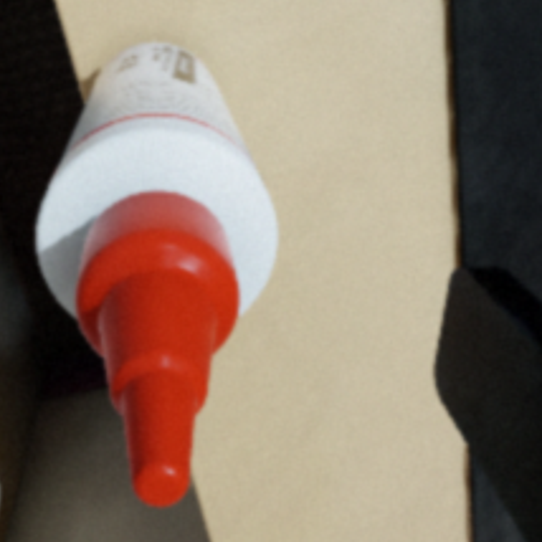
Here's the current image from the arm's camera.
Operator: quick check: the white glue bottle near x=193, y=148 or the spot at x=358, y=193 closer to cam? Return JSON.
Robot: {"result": "white glue bottle near x=193, y=148"}
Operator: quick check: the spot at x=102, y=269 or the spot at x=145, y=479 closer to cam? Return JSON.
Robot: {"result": "spot at x=145, y=479"}
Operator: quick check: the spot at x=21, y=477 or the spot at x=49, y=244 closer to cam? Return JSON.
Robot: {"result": "spot at x=49, y=244"}
